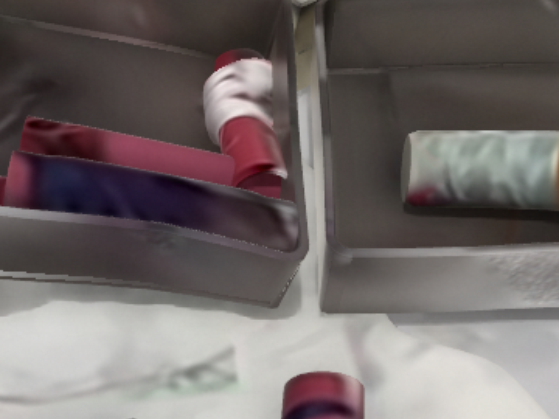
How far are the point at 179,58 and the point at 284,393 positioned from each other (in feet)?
0.300

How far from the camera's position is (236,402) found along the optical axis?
0.517 ft

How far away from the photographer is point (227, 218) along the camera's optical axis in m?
0.144

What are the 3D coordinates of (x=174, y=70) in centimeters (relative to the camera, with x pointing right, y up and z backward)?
(-2.6, 3.4, -19.5)

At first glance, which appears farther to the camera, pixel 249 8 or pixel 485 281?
pixel 249 8

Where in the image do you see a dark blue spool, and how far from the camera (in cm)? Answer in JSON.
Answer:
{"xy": [117, 191], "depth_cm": 13.8}

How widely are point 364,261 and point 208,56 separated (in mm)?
78

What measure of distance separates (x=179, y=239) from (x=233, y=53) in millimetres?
75

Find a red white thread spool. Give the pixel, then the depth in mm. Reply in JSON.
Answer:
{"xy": [235, 101], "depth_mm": 181}

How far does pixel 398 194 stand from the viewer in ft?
0.621

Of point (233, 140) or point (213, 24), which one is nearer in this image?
point (233, 140)

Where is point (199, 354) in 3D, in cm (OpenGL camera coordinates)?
(-1.7, -3.1, -16.4)

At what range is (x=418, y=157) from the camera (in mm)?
177

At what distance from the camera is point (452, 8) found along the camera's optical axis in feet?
0.662

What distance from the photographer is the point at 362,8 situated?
199mm

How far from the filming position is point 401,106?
0.679 feet

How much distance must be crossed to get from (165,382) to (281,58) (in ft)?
0.256

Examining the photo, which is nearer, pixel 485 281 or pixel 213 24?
pixel 485 281

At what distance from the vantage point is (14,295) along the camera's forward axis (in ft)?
0.549
